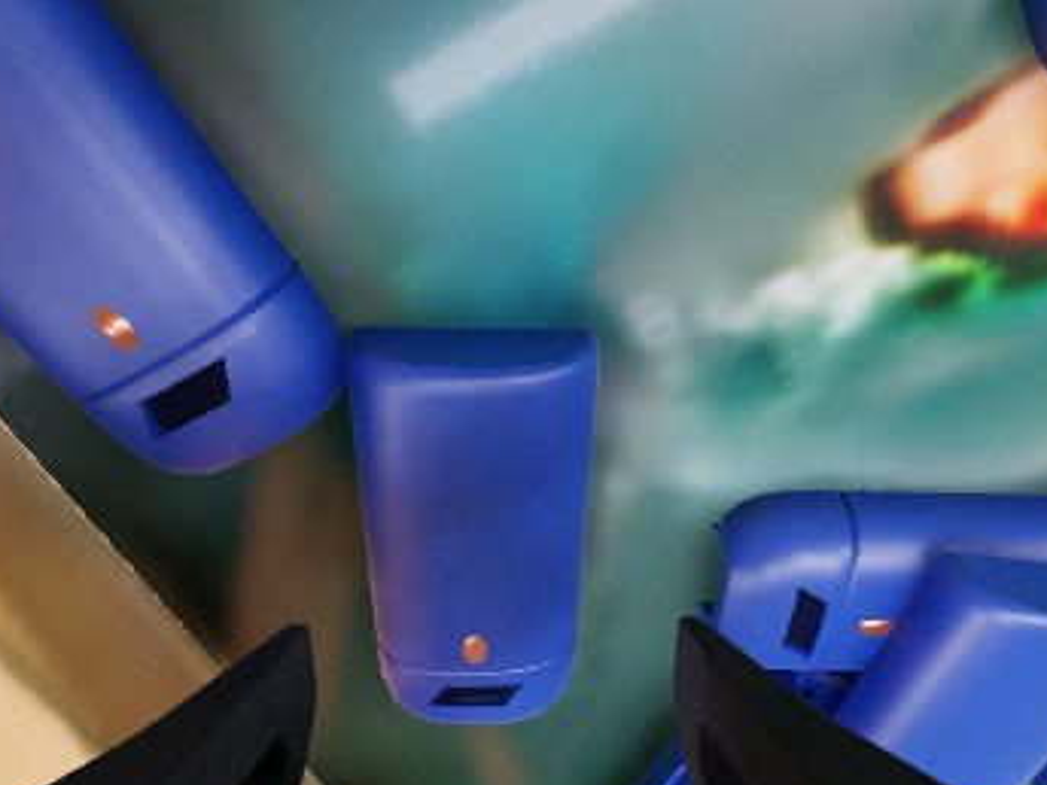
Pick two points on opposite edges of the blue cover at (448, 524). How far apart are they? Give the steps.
True span: about 4.0 cm
Edges: (365, 524), (587, 524)
Span in the image = 587 - 365 = 222 px
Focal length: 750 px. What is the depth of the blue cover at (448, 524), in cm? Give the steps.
Depth = focal length * true span / span in the image = 750 * 4.0 / 222 = 13.5 cm
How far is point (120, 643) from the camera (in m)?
0.135
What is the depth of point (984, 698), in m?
0.135
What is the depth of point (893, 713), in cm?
14.5
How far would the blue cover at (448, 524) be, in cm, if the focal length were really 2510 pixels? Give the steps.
Depth = focal length * true span / span in the image = 2510 * 4.0 / 222 = 45.2 cm
